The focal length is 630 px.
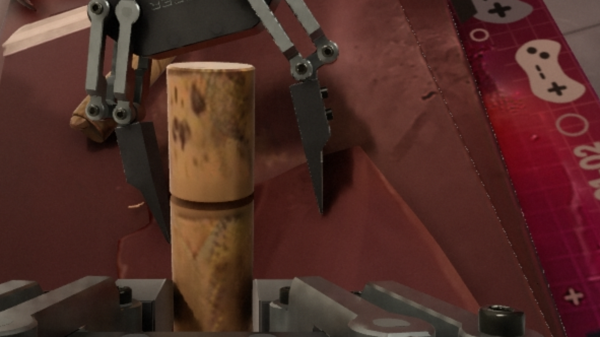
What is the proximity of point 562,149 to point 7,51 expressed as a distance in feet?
1.192

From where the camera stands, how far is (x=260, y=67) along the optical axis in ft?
1.201

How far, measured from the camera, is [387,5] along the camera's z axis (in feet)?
1.231

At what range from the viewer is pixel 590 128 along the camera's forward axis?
0.318 metres

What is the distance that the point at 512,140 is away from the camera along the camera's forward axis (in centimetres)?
32.3

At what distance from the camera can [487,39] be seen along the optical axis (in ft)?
1.211

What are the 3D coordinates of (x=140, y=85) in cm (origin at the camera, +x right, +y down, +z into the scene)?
(-7.6, -4.0, 29.6)

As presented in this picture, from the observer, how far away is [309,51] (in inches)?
14.39

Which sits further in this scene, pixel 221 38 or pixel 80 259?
pixel 80 259

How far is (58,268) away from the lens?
12.05 inches

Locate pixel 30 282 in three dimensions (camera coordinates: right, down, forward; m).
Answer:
(-0.047, 0.020, 0.106)

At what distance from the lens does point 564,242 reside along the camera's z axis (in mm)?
285

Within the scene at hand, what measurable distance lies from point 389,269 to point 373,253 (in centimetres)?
1.0

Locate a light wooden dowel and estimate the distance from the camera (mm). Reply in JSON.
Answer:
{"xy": [223, 285], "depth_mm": 169}

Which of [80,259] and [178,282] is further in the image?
[80,259]

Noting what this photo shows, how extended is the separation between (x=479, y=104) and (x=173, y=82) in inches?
7.91

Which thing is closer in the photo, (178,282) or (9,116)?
(178,282)

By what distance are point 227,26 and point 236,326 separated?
14.6 centimetres
